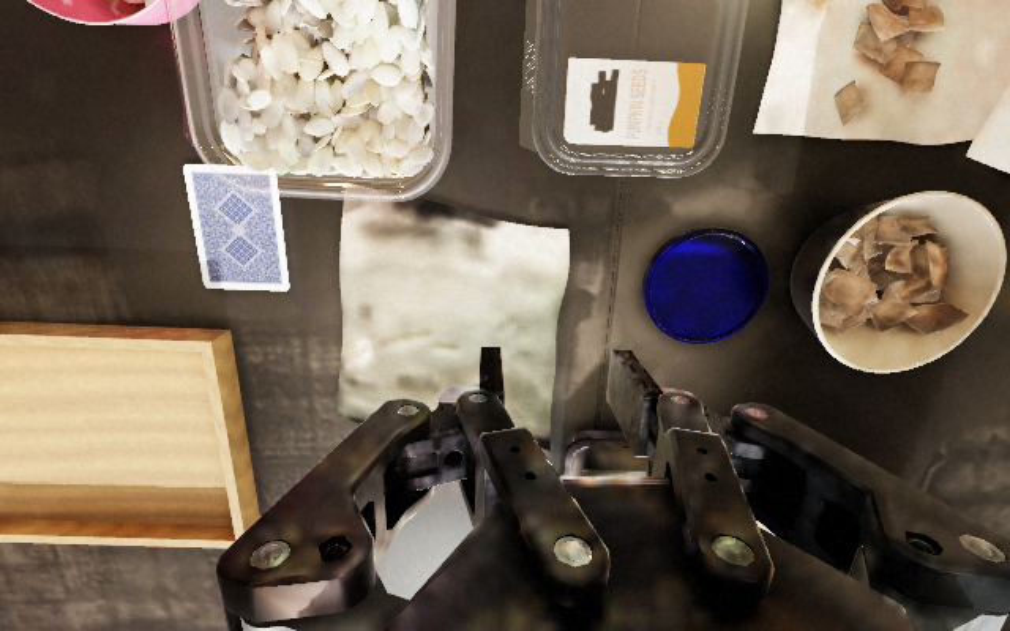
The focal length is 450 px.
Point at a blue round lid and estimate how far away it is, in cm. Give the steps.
Pixel: (703, 270)
Edge pixels: (660, 329), (750, 239)
Size in the image = √((750 − 660)² + (329 − 239)²) = 127 px
Actual size ≈ 8.7 cm
Distance from the camera = focal length × actual size / size in the image = 450 × 8.7 / 127 = 30.8 cm
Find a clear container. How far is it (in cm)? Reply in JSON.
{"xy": [185, 48], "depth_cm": 23.6}
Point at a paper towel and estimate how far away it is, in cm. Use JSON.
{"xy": [960, 51], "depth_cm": 29.2}
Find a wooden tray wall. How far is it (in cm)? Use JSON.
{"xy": [57, 533], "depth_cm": 38.4}
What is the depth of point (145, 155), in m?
0.311
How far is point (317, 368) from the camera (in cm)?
36.2
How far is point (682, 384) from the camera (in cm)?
36.9
